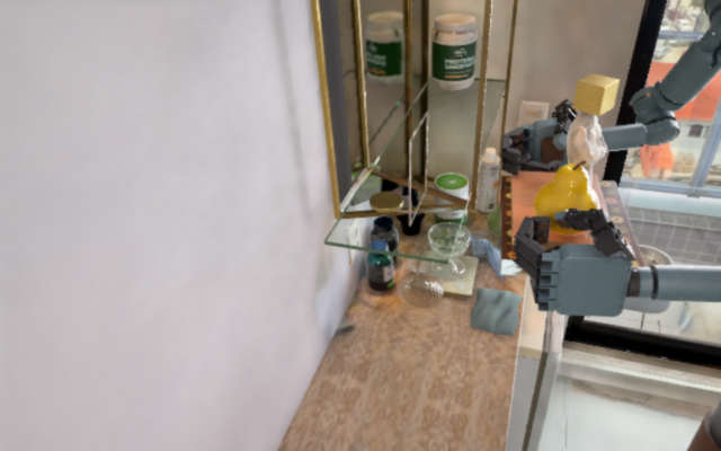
The distance of the white statuette at (587,98) from the spot at (374,20) is about 0.5 meters.
Measured from the camera, the gold disc at (386,204) is 1.0 meters away.
Between the white statuette at (587,98) and the spot at (640,399), the greater distance from the camera belongs to the spot at (640,399).
The depth of the big white tub at (453,53) is 1.5 meters.
In the real scene, the grey blue cloth at (484,317) and the big white tub at (453,53) are separated by 0.7 meters, point to point.
